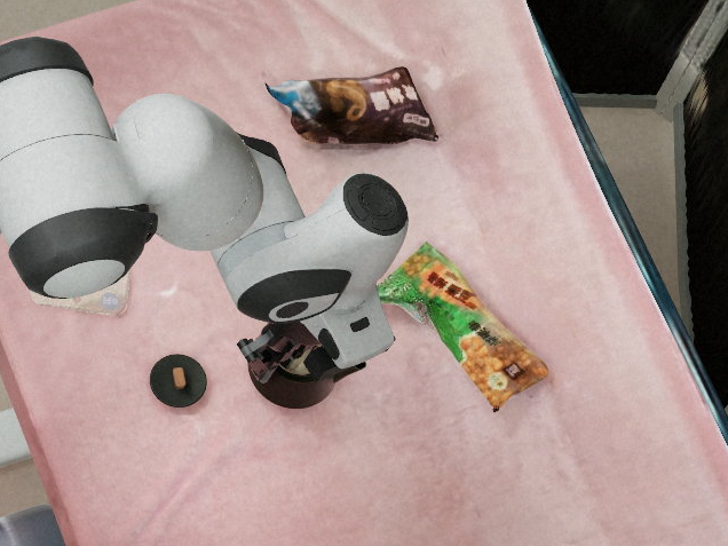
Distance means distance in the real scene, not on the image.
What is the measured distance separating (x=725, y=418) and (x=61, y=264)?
1037mm

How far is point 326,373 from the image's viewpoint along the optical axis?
2.54m

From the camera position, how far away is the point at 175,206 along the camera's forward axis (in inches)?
83.79

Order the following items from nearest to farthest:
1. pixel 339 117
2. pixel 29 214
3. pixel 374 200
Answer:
1. pixel 29 214
2. pixel 374 200
3. pixel 339 117

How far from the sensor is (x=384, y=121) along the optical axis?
2.88 meters

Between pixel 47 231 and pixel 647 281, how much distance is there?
103.1 cm

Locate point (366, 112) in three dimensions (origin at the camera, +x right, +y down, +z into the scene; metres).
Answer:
(0.003, -0.177, 2.861)

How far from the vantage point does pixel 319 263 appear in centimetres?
241.5

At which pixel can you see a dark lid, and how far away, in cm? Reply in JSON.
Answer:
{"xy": [177, 376], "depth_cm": 271.5}

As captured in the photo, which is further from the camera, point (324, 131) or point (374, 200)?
point (324, 131)

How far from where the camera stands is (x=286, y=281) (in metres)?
2.40

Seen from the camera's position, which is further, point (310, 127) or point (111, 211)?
point (310, 127)

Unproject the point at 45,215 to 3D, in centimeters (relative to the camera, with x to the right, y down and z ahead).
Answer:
(-25.0, -4.5, 203.6)

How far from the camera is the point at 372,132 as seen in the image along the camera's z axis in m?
2.88

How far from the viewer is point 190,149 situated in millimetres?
2104

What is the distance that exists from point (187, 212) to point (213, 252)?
305 mm

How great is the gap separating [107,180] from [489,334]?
0.80 meters

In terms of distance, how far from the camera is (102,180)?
2.06 meters

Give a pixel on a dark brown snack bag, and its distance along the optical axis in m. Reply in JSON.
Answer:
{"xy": [379, 110], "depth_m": 2.870}
